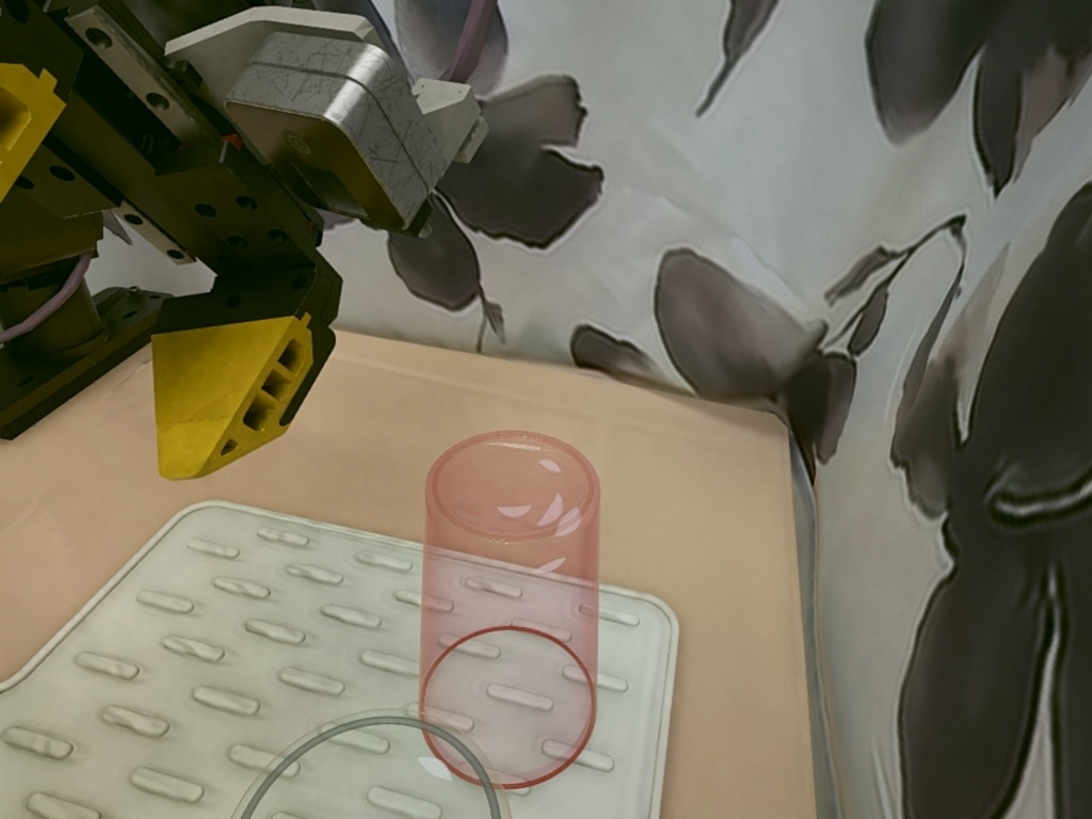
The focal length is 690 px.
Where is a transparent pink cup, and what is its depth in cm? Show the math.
Location: (532, 491)
Edges: (421, 607), (599, 612)
Size in the image = √((599 - 421)² + (612 - 607)²) = 178 px
True size ≈ 7.0 cm
Depth = focal length · true size / size in the image = 690 · 7.0 / 178 = 27.1 cm
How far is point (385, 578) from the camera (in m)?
0.397
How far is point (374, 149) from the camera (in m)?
0.167
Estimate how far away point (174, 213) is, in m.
0.225
